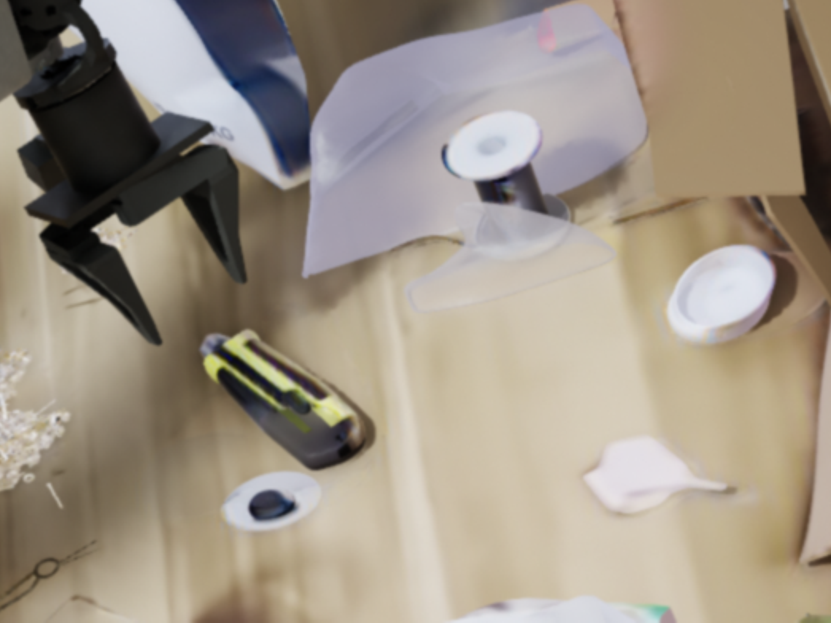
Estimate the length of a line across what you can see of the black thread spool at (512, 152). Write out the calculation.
Real size ≈ 5.6 cm
Edges: (501, 204), (522, 113)
Apparent size = sqrt((522 - 501)^2 + (204 - 113)^2) = 93 px
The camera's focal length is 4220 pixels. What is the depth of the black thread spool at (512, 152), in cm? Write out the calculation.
Depth = focal length * real size / apparent size = 4220 * 5.6 / 93 = 254.1 cm
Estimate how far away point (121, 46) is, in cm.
257.8
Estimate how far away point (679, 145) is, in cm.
236.6
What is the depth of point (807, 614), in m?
2.138
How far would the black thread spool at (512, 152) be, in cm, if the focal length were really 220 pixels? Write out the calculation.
Depth = focal length * real size / apparent size = 220 * 5.6 / 93 = 13.2 cm
